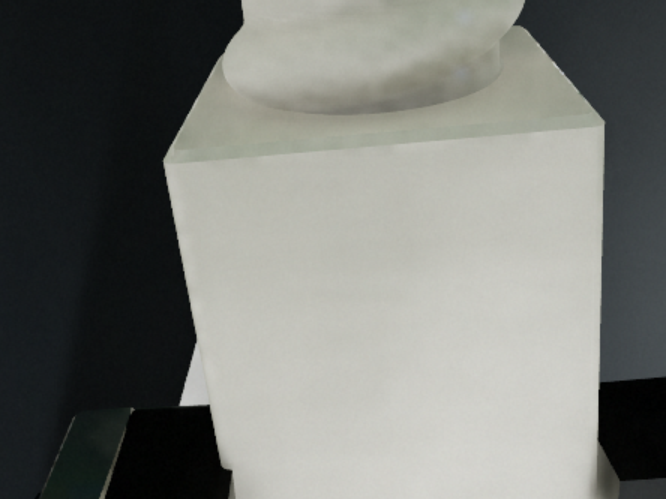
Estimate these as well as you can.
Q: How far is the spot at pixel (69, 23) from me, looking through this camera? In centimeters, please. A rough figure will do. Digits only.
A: 15
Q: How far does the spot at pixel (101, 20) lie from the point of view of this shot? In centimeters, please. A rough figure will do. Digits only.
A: 15
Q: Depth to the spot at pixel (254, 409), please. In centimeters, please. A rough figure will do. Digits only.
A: 7
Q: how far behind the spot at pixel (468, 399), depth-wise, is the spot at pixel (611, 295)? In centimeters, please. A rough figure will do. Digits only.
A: 10
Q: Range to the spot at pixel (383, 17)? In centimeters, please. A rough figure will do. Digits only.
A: 6
